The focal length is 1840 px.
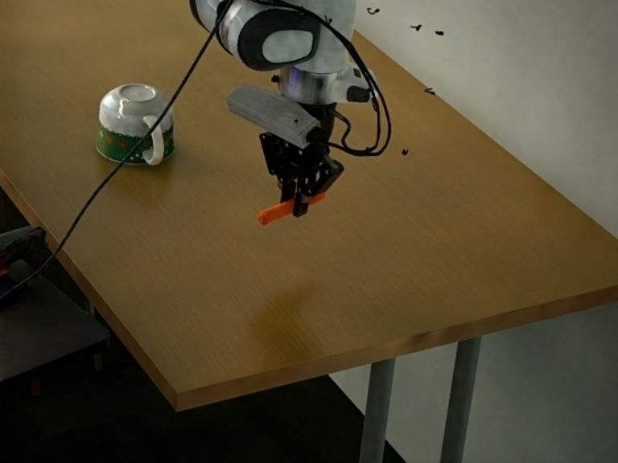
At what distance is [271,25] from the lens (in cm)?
228.9

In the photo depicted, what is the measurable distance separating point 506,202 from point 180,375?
0.68 m

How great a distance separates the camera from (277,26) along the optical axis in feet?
7.51

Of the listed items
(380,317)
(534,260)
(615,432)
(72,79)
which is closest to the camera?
(380,317)

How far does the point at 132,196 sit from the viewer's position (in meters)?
2.67

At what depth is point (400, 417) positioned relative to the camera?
335.5cm

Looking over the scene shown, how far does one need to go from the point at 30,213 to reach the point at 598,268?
80.9 centimetres

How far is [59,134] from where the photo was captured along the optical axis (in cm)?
280.8

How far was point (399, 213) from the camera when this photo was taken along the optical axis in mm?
2689

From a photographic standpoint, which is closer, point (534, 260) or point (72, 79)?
point (534, 260)

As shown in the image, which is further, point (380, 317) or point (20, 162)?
point (20, 162)

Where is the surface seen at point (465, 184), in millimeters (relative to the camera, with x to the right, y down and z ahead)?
(236, -71, 2782)

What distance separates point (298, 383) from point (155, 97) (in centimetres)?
96.4

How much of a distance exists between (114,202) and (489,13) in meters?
0.67

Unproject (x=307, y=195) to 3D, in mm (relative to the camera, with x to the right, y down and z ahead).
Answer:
(-2, -48, 2487)

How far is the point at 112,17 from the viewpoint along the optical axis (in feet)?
10.48

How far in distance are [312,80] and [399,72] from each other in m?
0.74

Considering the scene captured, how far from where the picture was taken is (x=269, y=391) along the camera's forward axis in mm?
3512

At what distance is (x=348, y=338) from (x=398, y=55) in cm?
85.8

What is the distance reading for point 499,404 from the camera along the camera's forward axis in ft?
10.00

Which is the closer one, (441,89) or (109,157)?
(109,157)

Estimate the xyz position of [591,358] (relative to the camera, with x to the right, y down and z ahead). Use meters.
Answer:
(0.429, 0.192, 2.793)

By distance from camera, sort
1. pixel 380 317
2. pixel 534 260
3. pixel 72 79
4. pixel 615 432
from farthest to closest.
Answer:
pixel 72 79
pixel 615 432
pixel 534 260
pixel 380 317
